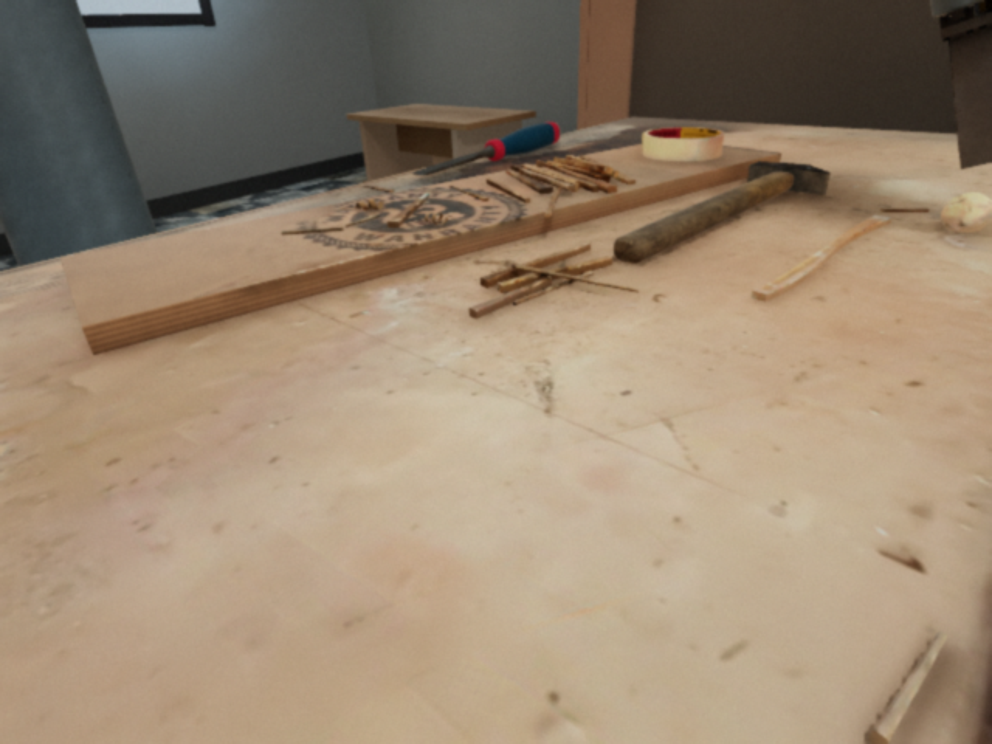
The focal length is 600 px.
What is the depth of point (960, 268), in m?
0.399
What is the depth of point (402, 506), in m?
0.221
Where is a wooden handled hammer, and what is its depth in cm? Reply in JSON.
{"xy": [706, 211], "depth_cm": 47.6}
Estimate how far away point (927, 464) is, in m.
0.230
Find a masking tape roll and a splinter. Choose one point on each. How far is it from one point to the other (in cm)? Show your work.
Masking tape roll: at (678, 148), depth ≈ 64.2 cm
Splinter: at (918, 678), depth ≈ 15.2 cm
Difference in the image plane ≈ 33.0 cm
Depth difference = 64.2 - 15.2 = 49.0 cm
Straight-line distance = sqrt(difference in the image plane^2 + depth difference^2) = sqrt(33.0^2 + 49.0^2) = 59.1 cm
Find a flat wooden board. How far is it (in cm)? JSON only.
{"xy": [172, 272], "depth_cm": 40.3}
